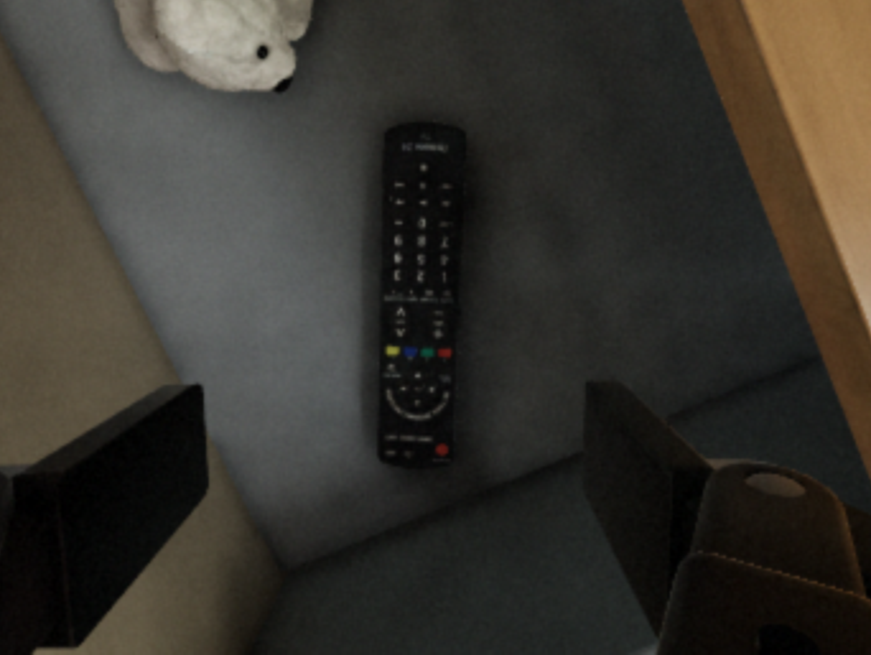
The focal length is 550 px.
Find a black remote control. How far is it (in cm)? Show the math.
Position in the image: (424, 411)
Opposite edges: (417, 468), (425, 122)
Apparent size = √((425 − 417)² + (468 − 122)²) = 346 px
Real size ≈ 21.2 cm
Distance from the camera = focal length × real size / apparent size = 550 × 21.2 / 346 = 33.7 cm
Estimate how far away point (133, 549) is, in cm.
7.7
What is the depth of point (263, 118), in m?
0.347
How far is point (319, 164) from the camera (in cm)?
35.0
